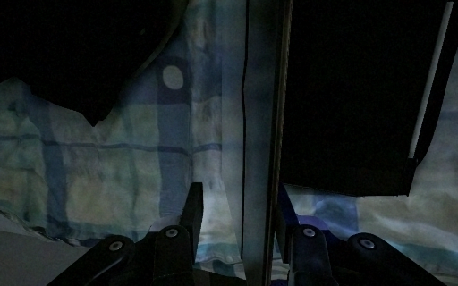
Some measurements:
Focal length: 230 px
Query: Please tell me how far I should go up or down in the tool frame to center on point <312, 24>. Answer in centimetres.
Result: A correction of 11.5 centimetres up.
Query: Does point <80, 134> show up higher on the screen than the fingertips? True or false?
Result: True.
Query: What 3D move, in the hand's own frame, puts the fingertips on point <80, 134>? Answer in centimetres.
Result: The gripper should go 28.4 centimetres left, 5.4 centimetres down and 29.1 centimetres forward.
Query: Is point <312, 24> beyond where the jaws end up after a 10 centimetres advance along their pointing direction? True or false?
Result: True.
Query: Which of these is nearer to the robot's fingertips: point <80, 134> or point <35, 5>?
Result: Point <35, 5>, it's closer.
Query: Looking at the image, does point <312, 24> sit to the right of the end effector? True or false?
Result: True.
